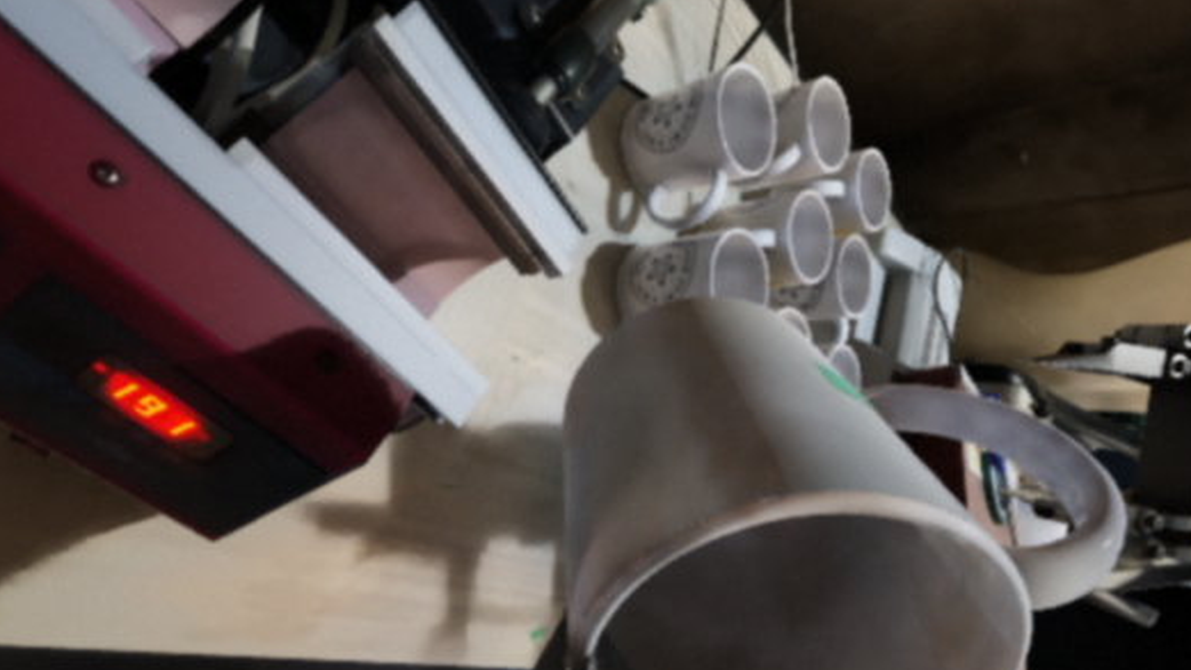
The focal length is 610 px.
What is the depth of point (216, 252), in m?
0.193
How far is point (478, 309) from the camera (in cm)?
43.9
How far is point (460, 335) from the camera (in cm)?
43.0
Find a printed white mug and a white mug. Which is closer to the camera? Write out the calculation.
Printed white mug: at (737, 133), depth: about 53.0 cm
White mug: at (677, 536), depth: about 9.9 cm
Comparison: 9.9 < 53.0
Closer: white mug
